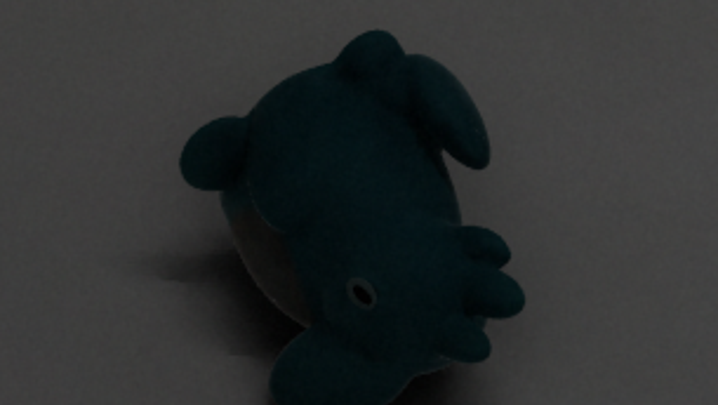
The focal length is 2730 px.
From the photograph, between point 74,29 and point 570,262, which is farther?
point 74,29

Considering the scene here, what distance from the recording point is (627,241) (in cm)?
60.6

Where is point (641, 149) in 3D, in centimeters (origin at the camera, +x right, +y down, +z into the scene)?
(6.5, -1.2, 62.5)

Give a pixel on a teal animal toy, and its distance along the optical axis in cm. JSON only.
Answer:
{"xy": [366, 248], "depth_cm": 55.4}

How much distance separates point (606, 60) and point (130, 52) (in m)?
0.11

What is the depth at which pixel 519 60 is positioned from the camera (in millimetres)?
644

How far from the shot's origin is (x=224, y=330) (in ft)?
1.92

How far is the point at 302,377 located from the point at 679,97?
130mm

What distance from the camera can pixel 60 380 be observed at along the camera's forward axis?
0.58m

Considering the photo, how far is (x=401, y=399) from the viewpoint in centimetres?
57.5

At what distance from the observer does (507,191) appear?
0.62m

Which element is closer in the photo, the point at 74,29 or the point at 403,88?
the point at 403,88

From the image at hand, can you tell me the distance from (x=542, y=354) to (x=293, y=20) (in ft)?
0.38

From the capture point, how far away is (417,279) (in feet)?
1.81

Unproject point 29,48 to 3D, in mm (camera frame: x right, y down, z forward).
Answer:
(-78, -36, 643)

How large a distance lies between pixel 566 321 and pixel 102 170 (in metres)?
0.11

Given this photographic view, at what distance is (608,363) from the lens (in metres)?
0.58

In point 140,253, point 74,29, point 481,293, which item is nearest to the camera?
point 481,293
